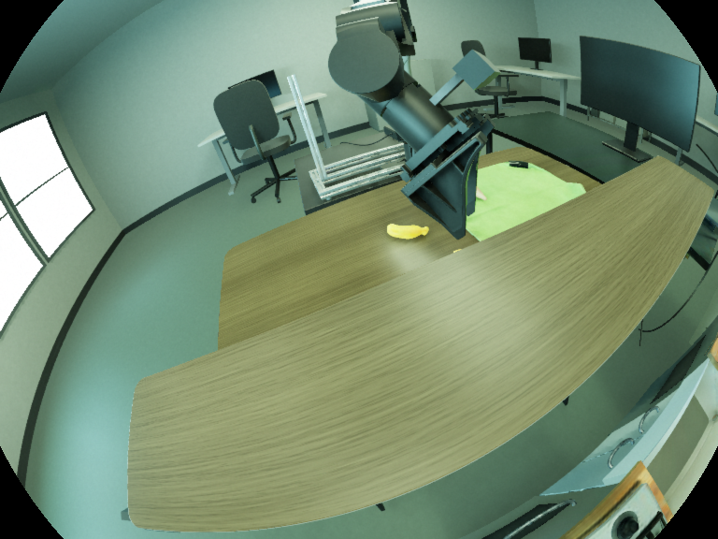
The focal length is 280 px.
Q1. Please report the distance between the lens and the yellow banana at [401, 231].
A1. 409 mm

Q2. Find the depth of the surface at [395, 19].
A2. 192 mm

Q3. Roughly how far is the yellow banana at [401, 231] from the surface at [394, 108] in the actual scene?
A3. 202 mm

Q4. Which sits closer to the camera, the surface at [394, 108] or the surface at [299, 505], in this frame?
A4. the surface at [299, 505]

